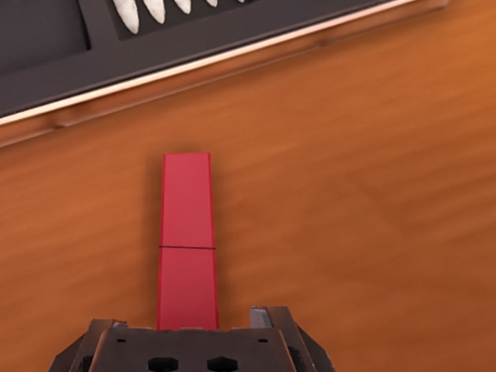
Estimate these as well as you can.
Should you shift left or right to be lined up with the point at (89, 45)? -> Left
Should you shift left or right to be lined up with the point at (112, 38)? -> Left
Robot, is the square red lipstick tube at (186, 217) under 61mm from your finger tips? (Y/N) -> Y
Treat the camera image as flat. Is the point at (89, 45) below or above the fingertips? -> Above
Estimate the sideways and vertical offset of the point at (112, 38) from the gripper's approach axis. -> Left by 1.2in; up by 3.8in
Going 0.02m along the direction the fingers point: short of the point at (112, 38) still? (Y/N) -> Y
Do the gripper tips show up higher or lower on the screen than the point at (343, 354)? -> Higher
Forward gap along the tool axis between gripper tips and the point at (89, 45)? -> Approximately 2.0in
